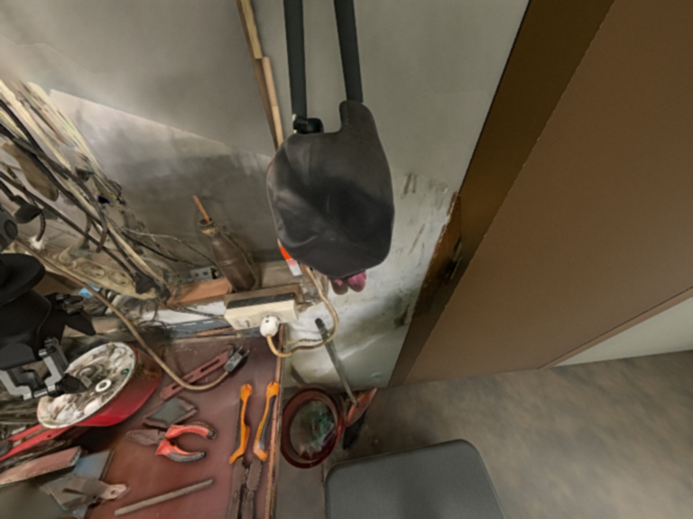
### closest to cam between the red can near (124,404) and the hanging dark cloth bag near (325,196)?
The hanging dark cloth bag is closest.

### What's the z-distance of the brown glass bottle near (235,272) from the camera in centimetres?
That's 42.4 cm.

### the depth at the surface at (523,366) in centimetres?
113.8 cm from the camera.

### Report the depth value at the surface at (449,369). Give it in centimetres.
Depth: 104.9 cm.

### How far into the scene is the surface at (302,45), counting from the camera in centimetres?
Around 16.7 cm.

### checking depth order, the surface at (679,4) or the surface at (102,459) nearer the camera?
It's the surface at (679,4).

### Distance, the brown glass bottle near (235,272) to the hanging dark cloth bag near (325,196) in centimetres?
Around 29.9 cm, point to point.

